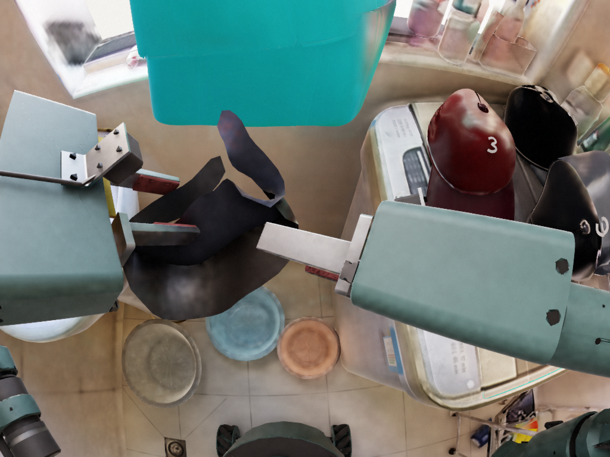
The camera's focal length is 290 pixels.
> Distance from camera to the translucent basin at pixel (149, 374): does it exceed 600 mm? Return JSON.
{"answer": true}
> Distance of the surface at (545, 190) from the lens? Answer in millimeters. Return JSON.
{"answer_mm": 326}
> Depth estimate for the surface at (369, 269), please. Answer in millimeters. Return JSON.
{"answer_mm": 99}
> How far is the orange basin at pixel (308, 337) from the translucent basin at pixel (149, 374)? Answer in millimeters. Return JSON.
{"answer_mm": 693}
